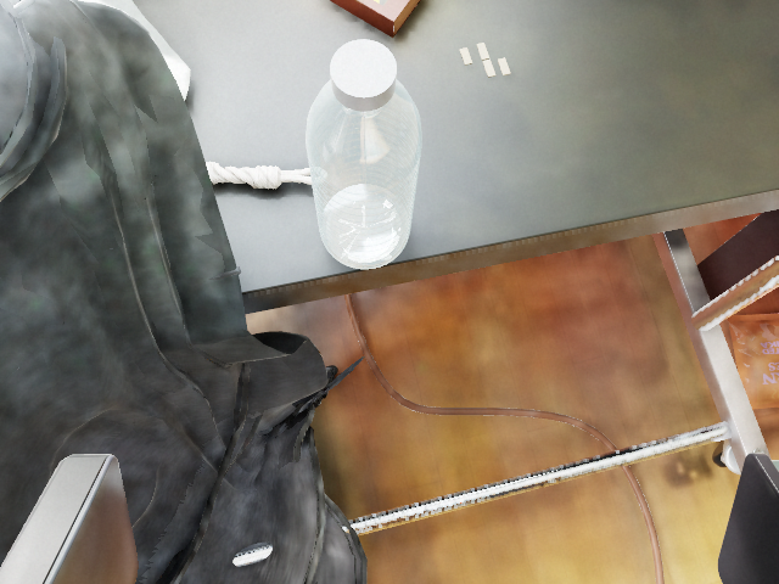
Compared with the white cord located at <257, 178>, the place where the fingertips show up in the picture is lower.
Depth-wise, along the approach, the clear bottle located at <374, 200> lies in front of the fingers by 296 millimeters.
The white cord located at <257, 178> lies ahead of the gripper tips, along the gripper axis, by 418 millimeters.
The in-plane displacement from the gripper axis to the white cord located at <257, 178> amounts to 95 millimeters to the left and 97 millimeters down.
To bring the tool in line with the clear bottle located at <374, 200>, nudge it left.
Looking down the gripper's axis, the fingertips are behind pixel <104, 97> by 259 millimeters.
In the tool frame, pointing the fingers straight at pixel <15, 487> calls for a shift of 218 millimeters to the left and 227 millimeters down.
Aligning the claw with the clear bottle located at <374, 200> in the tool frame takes 13 millimeters to the left and 68 millimeters down.
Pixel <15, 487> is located 407 millimeters from the end effector's fingertips.
